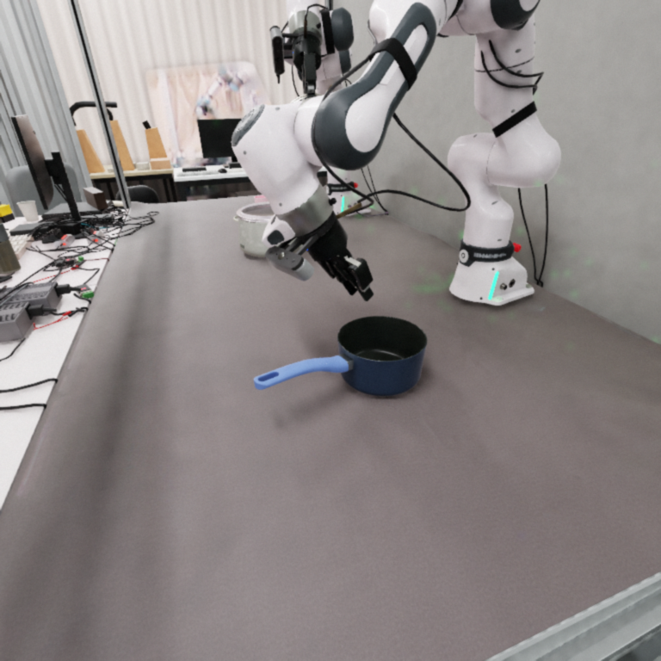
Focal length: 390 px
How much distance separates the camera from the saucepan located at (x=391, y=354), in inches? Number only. 32.7
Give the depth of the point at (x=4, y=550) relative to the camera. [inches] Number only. 18.8
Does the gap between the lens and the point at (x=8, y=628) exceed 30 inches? No.
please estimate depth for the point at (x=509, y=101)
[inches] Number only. 30.9
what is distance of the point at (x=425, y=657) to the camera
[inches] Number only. 14.8
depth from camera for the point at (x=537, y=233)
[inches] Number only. 43.9
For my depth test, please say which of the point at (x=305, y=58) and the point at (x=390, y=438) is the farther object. point at (x=305, y=58)
